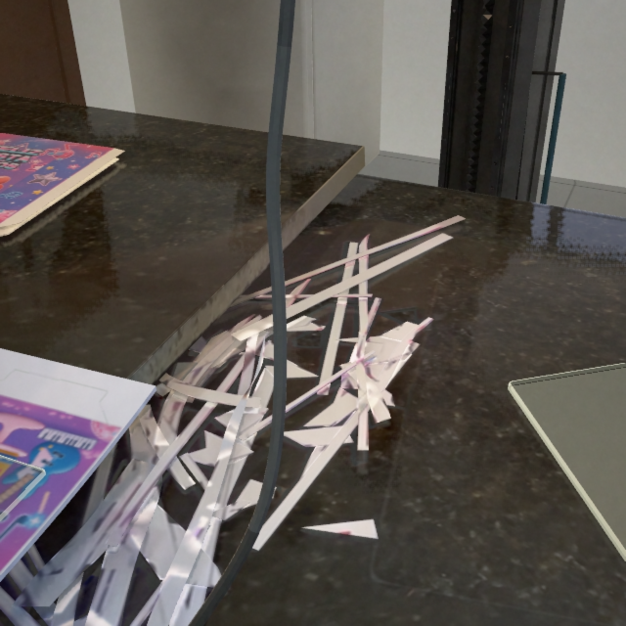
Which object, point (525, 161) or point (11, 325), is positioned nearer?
point (11, 325)

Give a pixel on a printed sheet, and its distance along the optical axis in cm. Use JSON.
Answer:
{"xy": [21, 158], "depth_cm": 72.1}

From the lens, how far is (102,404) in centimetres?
42.7

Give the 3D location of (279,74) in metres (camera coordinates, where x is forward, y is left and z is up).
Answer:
(0.194, 0.008, 0.058)

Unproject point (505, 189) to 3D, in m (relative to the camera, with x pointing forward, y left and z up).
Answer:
(1.236, -0.296, 0.191)

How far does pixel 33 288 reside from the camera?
0.548m

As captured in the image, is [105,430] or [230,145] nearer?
[105,430]

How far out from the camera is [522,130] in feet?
3.924

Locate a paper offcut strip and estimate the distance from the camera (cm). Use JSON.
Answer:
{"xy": [172, 421], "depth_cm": 48.7}

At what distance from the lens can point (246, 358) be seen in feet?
1.753

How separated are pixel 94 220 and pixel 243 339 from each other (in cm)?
17.6

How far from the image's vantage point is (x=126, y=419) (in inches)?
16.44

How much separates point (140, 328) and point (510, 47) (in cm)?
81.4

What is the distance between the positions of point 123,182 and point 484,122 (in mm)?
736

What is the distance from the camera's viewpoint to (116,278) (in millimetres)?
556

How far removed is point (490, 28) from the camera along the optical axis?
45.51 inches

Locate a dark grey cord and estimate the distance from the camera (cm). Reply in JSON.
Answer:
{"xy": [208, 605], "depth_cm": 23.0}

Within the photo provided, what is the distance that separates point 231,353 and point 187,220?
0.135 m

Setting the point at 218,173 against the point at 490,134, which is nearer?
the point at 218,173

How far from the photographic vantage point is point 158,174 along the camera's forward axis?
705 millimetres
